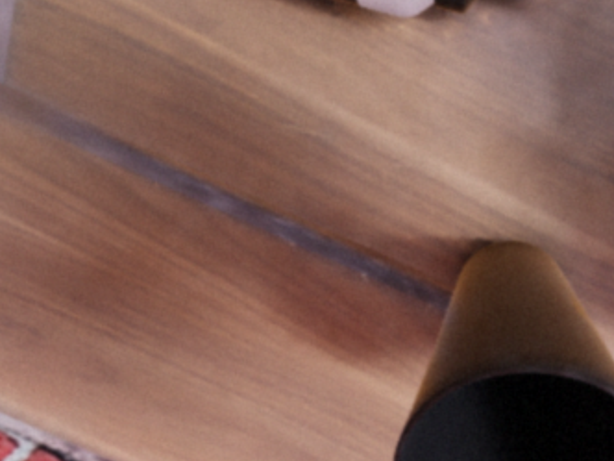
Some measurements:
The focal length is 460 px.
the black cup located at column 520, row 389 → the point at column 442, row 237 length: 106 millimeters.
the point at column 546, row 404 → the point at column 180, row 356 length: 275 millimeters.
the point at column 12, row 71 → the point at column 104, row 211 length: 99 millimeters.
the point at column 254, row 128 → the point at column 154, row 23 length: 82 millimeters.
